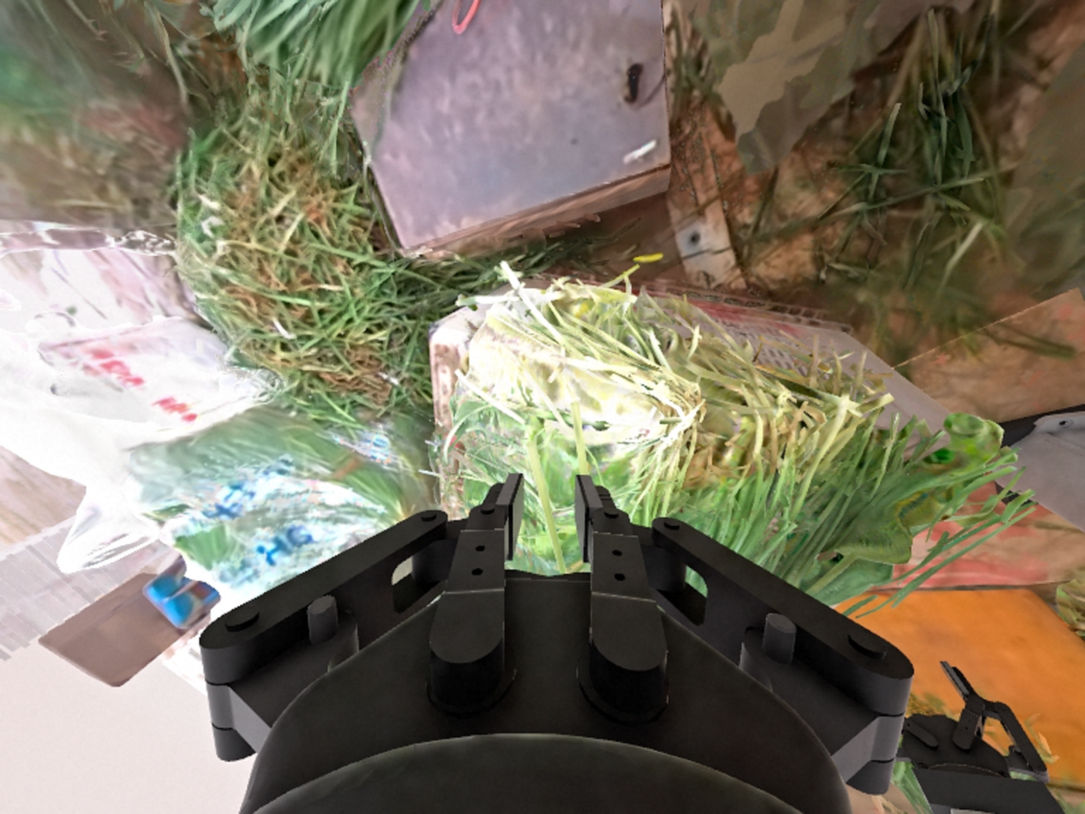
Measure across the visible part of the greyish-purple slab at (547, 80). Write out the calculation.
Real span ~ 36.2 cm
Edges: (360, 142), (663, 43)
Span in the image = sqrt((663 - 360)**2 + (142 - 43)**2) = 319 px
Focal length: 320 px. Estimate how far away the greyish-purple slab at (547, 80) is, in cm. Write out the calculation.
Depth = focal length * real span / span in the image = 320 * 36.2 / 319 = 36.3 cm
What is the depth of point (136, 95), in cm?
61.0
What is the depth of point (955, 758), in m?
0.363
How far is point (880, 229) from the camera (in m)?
0.486
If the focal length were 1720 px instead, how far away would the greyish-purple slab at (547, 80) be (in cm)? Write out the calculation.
Depth = focal length * real span / span in the image = 1720 * 36.2 / 319 = 195.2 cm
